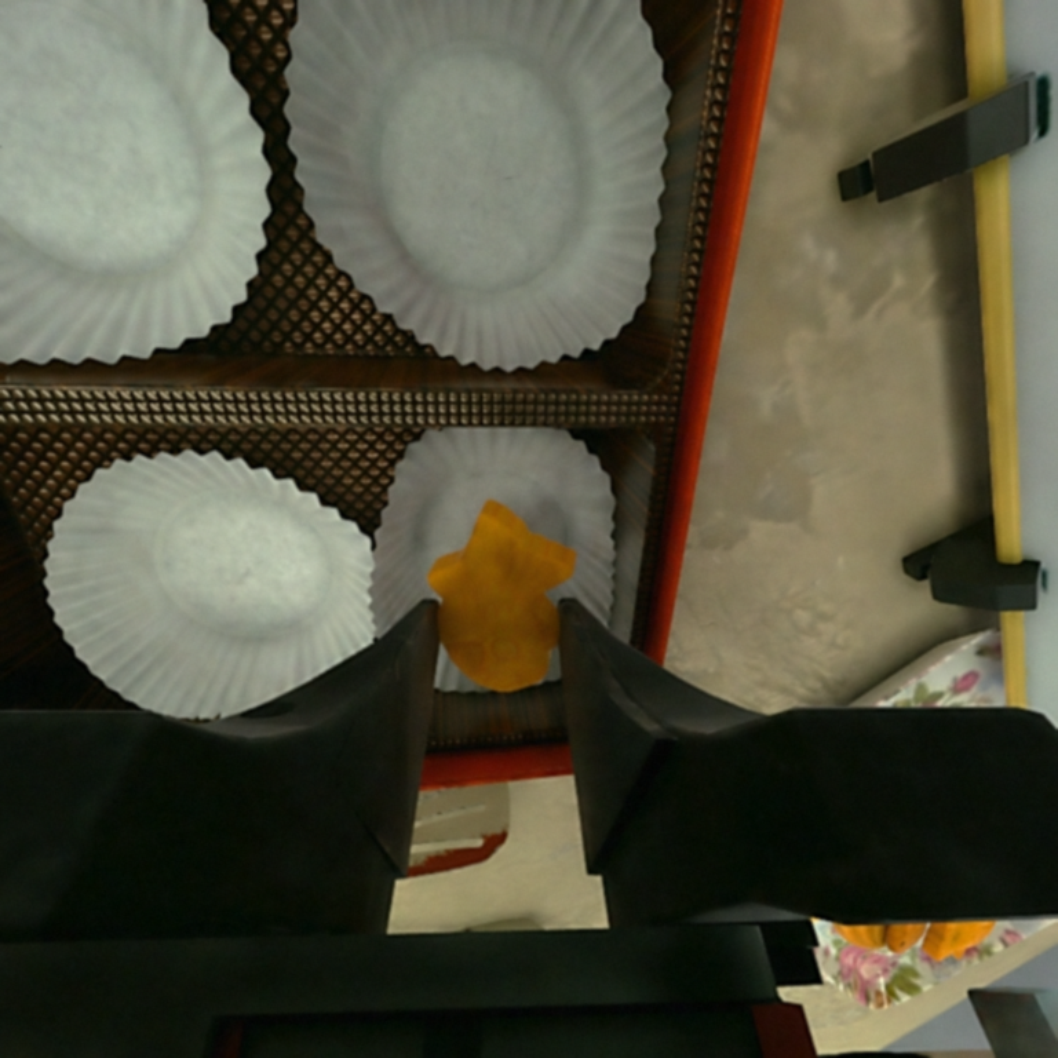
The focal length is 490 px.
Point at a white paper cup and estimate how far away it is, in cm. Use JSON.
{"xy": [481, 254], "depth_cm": 13.8}
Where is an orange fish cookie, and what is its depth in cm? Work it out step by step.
Location: (496, 617)
Opposite edges: (436, 559), (557, 638)
Size in the image = sqrt((557 - 436)^2 + (638 - 559)^2) = 145 px
True size: about 4.1 cm
Distance from the camera = focal length * true size / size in the image = 490 * 4.1 / 145 = 13.9 cm
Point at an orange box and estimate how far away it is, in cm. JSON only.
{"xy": [723, 218], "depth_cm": 9.8}
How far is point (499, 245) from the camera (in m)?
0.137
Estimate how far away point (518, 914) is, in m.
0.278
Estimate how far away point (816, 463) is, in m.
0.184
